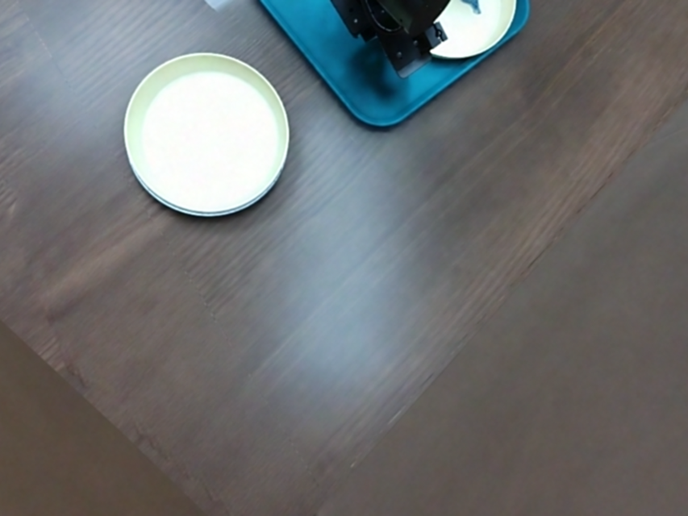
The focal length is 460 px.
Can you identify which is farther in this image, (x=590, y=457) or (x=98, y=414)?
(x=98, y=414)

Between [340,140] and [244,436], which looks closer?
[244,436]

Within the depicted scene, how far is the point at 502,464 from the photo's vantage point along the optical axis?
12.97 inches

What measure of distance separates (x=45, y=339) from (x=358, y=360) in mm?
358

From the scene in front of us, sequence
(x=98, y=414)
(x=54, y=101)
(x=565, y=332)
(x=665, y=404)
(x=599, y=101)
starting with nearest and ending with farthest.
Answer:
(x=665, y=404) < (x=565, y=332) < (x=98, y=414) < (x=54, y=101) < (x=599, y=101)

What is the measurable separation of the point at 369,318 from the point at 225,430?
0.699 feet

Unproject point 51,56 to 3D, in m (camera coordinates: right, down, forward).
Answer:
(-0.350, -0.242, 0.555)

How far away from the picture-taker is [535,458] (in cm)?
30.7

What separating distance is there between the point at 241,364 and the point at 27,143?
0.359 metres

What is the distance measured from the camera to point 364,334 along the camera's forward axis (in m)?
0.562

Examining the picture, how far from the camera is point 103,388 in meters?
0.524

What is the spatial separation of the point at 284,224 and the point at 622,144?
1.571 feet

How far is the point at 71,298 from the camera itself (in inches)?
20.87

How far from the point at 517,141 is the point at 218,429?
1.724 ft

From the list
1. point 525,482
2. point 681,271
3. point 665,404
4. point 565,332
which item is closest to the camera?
point 665,404

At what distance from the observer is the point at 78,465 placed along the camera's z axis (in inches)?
16.41

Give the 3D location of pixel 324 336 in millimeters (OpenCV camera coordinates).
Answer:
(-23, 96, 556)

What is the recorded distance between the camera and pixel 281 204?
0.567m

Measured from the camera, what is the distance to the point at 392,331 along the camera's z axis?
56.6 centimetres

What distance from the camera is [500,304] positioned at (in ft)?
1.917

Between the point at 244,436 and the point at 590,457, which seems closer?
the point at 590,457

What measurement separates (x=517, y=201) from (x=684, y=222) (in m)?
0.224

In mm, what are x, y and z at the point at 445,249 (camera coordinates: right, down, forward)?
(131, -11, 584)
